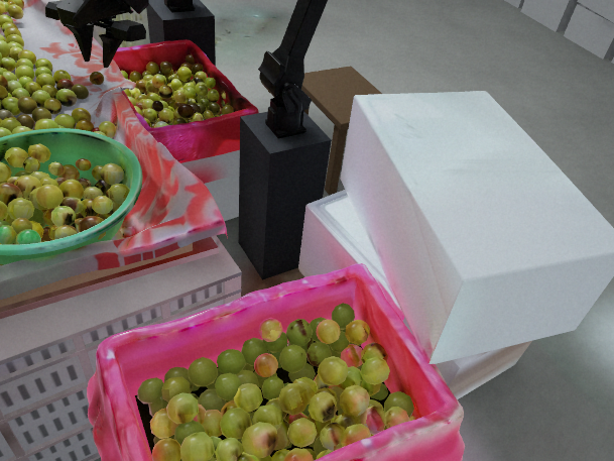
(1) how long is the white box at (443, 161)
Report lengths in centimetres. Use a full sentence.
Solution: The longest measurement of the white box at (443, 161) is around 44.3 cm.
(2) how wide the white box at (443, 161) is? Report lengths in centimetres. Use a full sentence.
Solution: The true width of the white box at (443, 161) is 30.7 cm.
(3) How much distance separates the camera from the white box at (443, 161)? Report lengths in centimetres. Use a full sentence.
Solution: By my estimate, the white box at (443, 161) is 79.3 cm from the camera.
